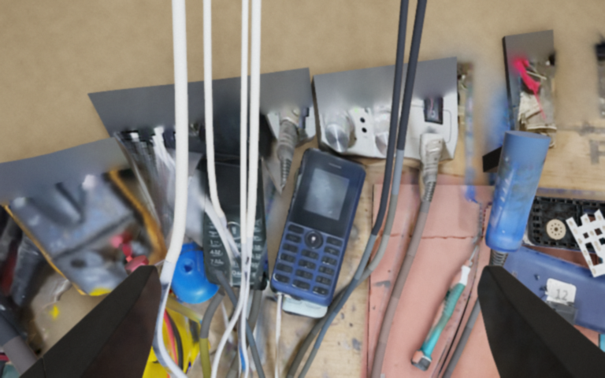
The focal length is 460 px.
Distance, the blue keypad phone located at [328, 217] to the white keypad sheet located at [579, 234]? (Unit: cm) about 21.5 centimetres
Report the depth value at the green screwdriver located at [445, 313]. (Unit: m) about 0.378 metres
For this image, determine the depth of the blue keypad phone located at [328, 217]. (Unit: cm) about 37.2 centimetres
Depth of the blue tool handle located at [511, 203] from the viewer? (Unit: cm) about 34.0 centimetres
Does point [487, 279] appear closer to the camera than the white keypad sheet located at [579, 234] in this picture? yes
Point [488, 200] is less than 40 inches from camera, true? yes
